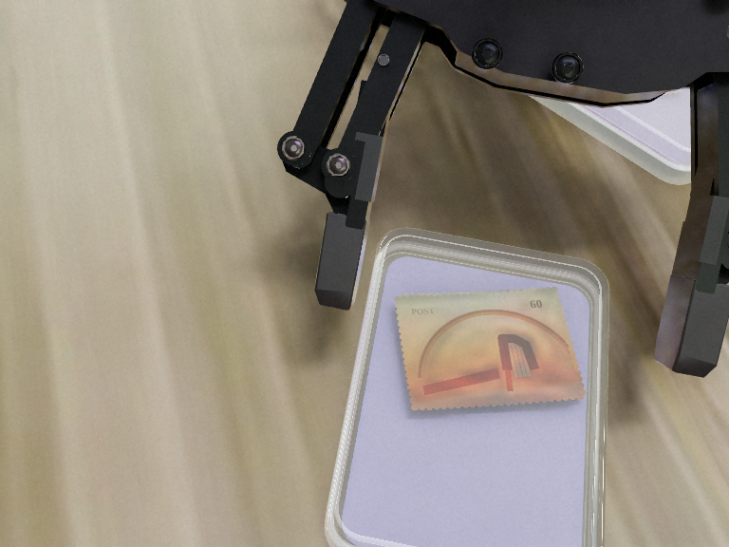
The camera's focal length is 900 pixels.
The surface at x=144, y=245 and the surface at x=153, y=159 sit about 0.030m from each other.
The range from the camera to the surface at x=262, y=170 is 0.252m.
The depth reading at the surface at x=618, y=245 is 0.248m.
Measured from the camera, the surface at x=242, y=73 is 0.272m away.
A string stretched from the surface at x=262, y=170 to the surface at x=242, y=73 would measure 0.038m.
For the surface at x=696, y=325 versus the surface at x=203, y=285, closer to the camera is the surface at x=696, y=325.
